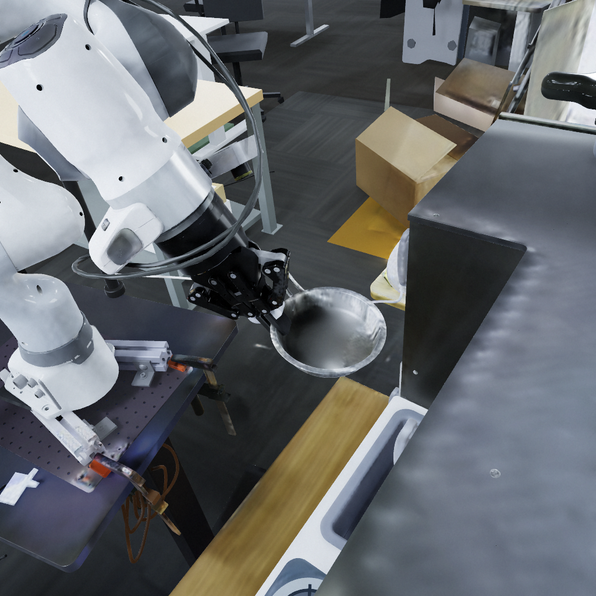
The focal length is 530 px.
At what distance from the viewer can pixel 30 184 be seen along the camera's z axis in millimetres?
787

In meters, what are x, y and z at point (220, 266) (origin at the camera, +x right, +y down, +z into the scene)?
(-0.077, -0.031, 0.527)

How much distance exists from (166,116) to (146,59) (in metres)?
0.062

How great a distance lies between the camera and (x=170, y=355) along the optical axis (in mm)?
1097

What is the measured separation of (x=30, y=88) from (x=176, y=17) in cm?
19.7

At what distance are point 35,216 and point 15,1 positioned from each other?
12.28 inches

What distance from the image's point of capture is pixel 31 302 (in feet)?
2.733

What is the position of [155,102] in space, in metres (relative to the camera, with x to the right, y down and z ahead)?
(-0.136, -0.186, 0.505)

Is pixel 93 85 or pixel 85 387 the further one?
pixel 85 387

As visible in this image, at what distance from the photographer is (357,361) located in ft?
1.885

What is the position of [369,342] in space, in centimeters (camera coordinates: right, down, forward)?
(8.0, 5.0, 59.2)

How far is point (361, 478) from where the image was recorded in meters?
0.790

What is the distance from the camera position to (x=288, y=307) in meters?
0.604

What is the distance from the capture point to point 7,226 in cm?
76.2

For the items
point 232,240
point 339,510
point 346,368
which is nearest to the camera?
point 232,240

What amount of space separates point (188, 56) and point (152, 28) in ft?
0.134

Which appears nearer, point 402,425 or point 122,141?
point 122,141

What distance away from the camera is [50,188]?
0.804m

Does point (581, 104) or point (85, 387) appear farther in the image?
point (85, 387)

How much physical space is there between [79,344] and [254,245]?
54.3 cm

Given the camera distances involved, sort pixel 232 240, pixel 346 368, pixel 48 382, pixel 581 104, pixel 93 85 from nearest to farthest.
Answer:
pixel 93 85 < pixel 232 240 < pixel 346 368 < pixel 581 104 < pixel 48 382

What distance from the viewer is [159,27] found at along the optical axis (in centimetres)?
49.0

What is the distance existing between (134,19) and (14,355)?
0.722 m
